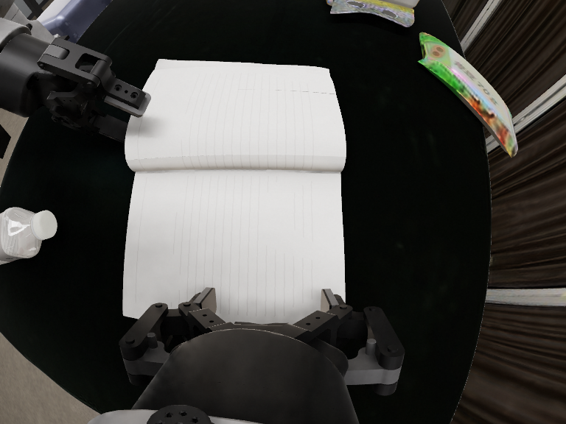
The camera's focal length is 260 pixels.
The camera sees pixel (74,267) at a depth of 0.219 meters.
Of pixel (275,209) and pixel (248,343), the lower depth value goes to pixel (248,343).
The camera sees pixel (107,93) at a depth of 0.155 meters.
